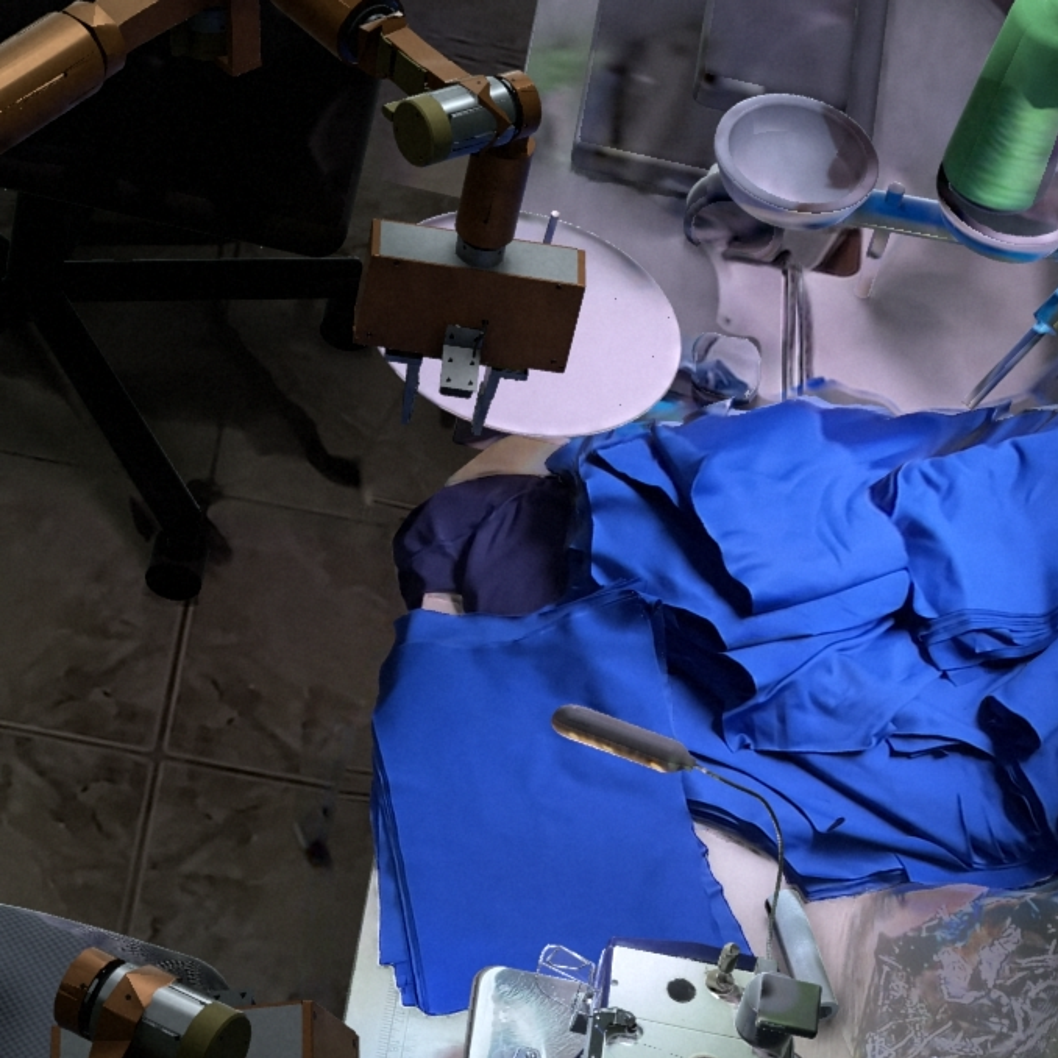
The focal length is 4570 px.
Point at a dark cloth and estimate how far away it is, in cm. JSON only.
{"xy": [515, 532], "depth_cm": 351.7}
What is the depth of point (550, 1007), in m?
3.135
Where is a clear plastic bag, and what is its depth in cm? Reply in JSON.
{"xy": [979, 983], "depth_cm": 333.9}
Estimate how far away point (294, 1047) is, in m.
2.527
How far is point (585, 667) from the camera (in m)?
3.430
